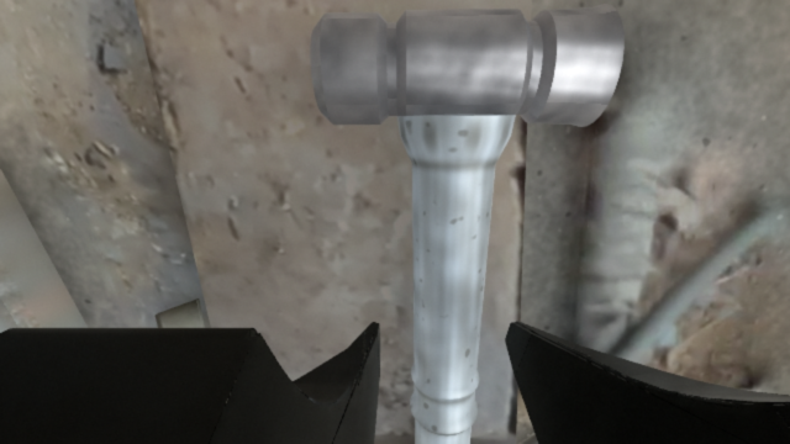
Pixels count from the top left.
The forward distance from the fingertips along the approach axis to the silver hammer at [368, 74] is three centimetres.
The forward distance from the fingertips along the approach axis to the surface at [209, 32] is seven centimetres.
The TCP must translate sideways to align with the silver hammer, by three centimetres left.
The separation between the fingertips and the surface at [507, 290] measures five centimetres.
Relative to the gripper, the surface at [209, 32] is on the left.
Measured against the claw, the surface at [195, 233] lies left.
